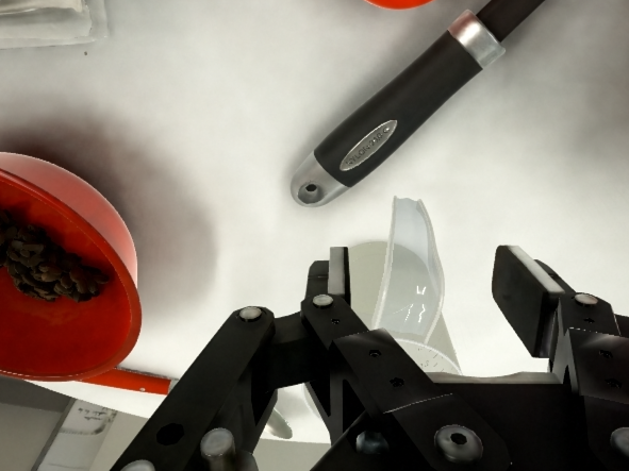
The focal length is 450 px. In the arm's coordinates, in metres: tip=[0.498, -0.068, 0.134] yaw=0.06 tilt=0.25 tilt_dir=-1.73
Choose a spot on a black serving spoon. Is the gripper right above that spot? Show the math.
Black serving spoon: at (460, 49)
Where the gripper would land: (400, 153)
Gap right in the picture ≈ 0.018 m
Gap up in the picture ≈ 0.062 m
Picture right, in the arm's axes = (cos(yaw), sin(yaw)) = (cos(0.06), sin(0.06)) = (0.998, 0.060)
Picture up, in the arm's axes = (-sin(yaw), cos(yaw)) = (-0.060, 0.998)
Move = gap right × picture right + gap up × picture up = 0.018 × (0.998, 0.060) + 0.062 × (-0.060, 0.998) = (0.014, 0.063) m
Goal = tip + move = (0.498, -0.068) + (0.014, 0.063) = (0.512, -0.005) m
Distance to move = √(0.014² + 0.063²) = 0.065 m
Lined up (within 0.02 m)? 0.065 ≥ 0.02, so no
